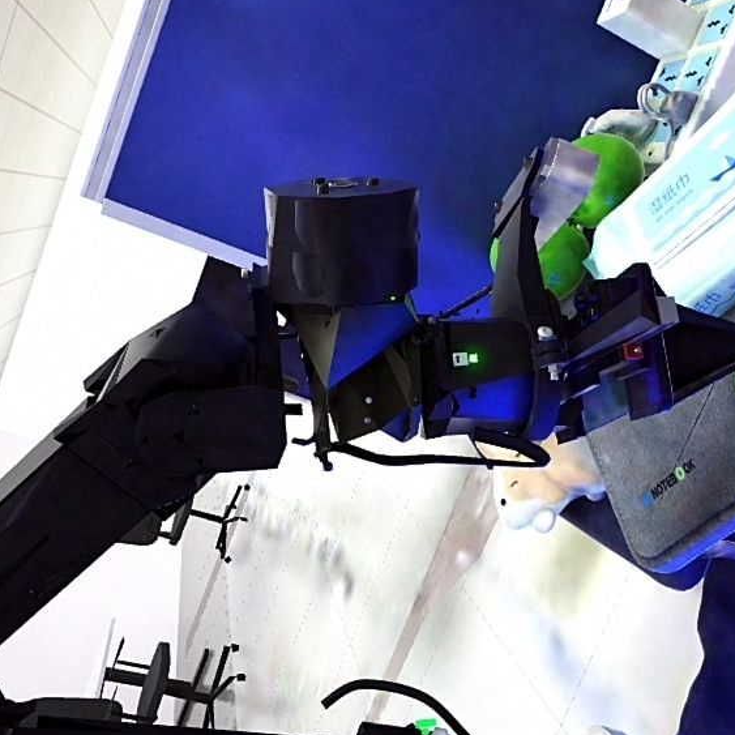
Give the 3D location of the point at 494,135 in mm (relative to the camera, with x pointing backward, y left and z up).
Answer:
(-615, -114, 209)

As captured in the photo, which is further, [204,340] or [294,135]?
[294,135]

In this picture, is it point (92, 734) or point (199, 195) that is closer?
point (92, 734)

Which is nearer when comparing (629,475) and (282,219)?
(282,219)

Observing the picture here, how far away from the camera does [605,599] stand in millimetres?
1548

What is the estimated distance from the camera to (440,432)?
0.980 ft

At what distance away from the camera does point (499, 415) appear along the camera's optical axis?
0.967ft

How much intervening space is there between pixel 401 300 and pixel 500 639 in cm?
179.2

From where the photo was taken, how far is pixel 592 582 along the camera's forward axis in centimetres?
160.4

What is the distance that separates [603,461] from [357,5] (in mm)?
415

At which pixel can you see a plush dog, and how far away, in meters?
(534, 508), 0.980 meters

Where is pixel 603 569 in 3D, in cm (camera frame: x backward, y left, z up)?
(-158.2, -54.5, -46.7)

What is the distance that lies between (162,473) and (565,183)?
0.686 ft

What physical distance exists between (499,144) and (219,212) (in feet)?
0.84

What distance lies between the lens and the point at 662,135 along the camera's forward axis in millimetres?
569

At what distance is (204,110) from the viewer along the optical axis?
1.823ft

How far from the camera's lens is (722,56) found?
20.87 inches

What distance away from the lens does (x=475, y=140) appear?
612 mm
